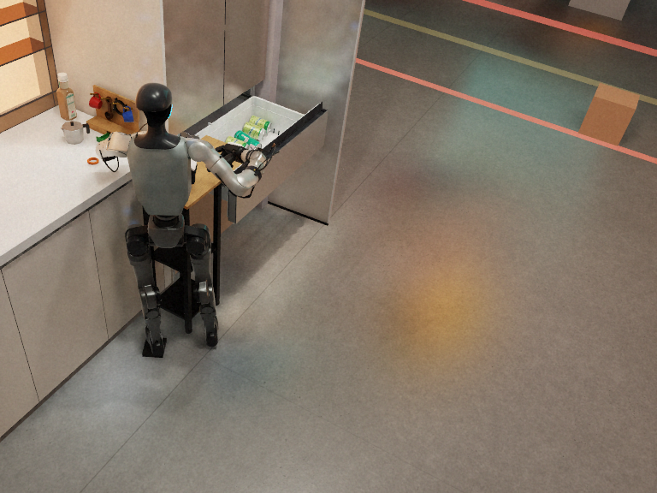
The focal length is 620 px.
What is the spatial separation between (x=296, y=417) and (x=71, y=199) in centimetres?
128.5

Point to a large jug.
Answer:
(77, 132)

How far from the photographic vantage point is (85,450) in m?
2.470

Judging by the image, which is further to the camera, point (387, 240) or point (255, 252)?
point (387, 240)

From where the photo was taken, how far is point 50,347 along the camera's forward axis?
8.154 ft

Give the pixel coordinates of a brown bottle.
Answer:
[65,114]

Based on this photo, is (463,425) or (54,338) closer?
(54,338)

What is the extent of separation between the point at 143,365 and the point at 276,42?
5.566 ft

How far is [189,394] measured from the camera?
2.729 metres

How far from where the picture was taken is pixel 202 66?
106.55 inches

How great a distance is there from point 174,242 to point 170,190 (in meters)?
0.257

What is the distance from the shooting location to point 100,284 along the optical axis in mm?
2620

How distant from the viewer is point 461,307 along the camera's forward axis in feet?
11.009

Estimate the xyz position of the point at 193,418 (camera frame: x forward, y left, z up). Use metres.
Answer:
(2.638, 0.569, -0.728)

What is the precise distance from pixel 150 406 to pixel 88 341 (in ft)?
1.301

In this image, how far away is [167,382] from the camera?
2.761 meters

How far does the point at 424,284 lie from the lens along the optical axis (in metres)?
3.459

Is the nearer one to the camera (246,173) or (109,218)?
(246,173)

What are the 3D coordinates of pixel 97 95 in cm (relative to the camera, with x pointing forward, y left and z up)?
(263.5, 97.7, 63.7)
